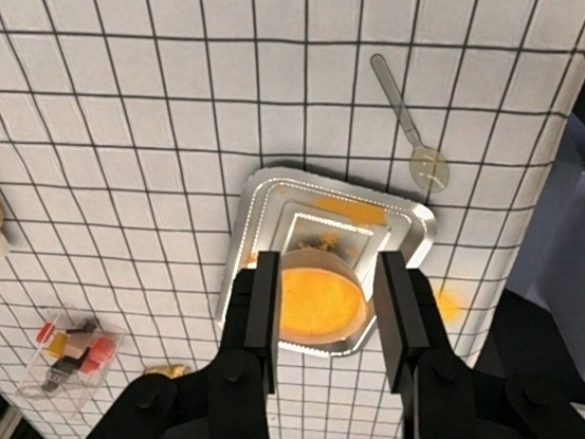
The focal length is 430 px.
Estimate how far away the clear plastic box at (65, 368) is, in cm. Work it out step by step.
True span ≈ 13.2 cm
Edge pixels: (48, 410), (89, 315)
Span in the image = √((89 - 48)² + (410 - 315)²) = 103 px
Depth = focal length · true span / span in the image = 430 · 13.2 / 103 = 55.1 cm
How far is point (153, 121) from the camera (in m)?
0.366
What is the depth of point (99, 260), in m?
0.485
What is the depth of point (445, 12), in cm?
29.4
